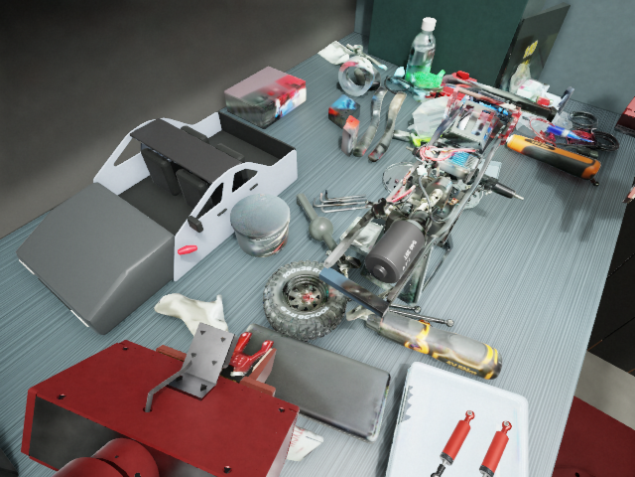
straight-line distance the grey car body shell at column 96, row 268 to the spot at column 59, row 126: 235 millimetres
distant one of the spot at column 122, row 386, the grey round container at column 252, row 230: The grey round container at column 252, row 230
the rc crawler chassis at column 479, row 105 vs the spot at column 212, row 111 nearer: The rc crawler chassis at column 479, row 105
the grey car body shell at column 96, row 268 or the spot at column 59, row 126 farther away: The spot at column 59, row 126
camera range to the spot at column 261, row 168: 515 millimetres
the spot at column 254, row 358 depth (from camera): 388 millimetres
